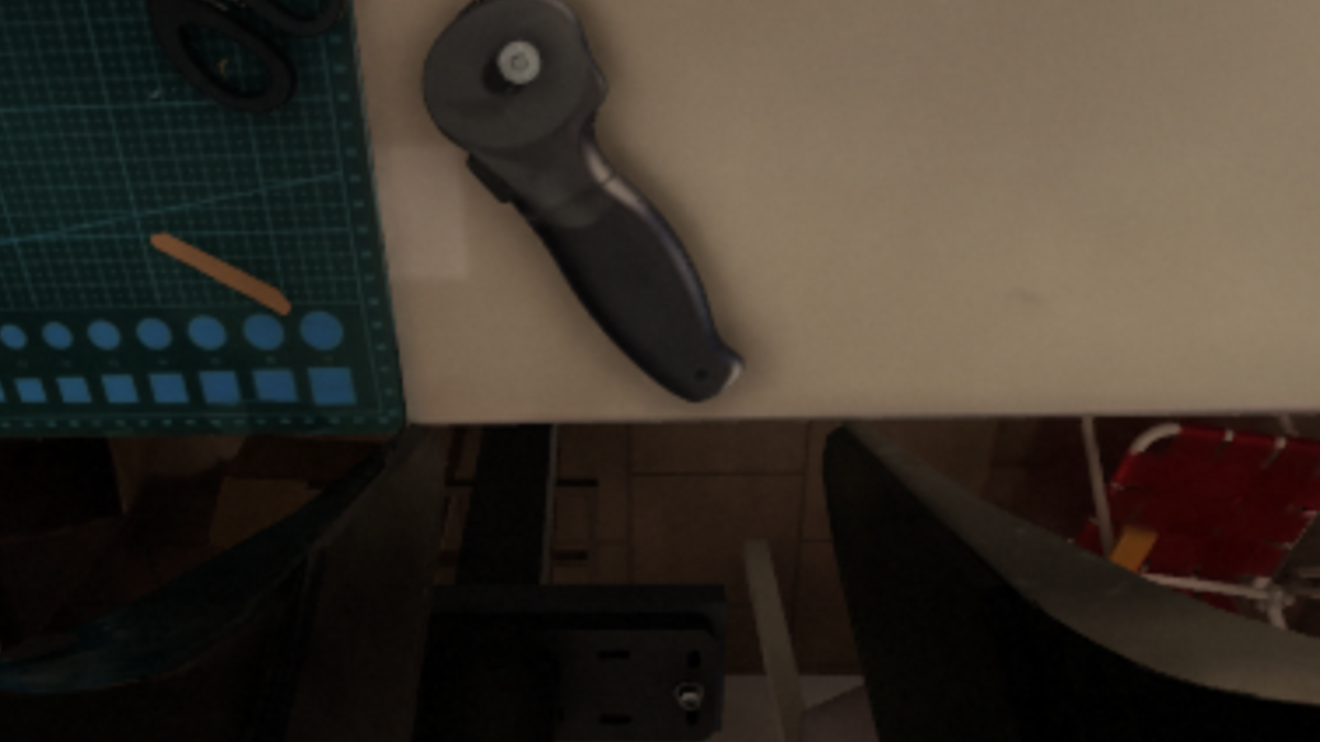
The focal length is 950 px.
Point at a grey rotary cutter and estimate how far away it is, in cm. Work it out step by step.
Position in the image: (484, 85)
Opposite edges: (472, 3), (655, 381)
Size in pixels = sqrt((655 - 472)**2 + (381 - 3)**2) = 420 px
Real size ~ 15.0 cm
Distance from the camera = focal length * real size / size in pixels = 950 * 15.0 / 420 = 33.9 cm
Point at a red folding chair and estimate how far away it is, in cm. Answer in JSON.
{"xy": [1202, 491], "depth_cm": 137.8}
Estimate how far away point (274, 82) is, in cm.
32.2
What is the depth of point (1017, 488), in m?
1.636
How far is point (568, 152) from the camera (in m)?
0.321
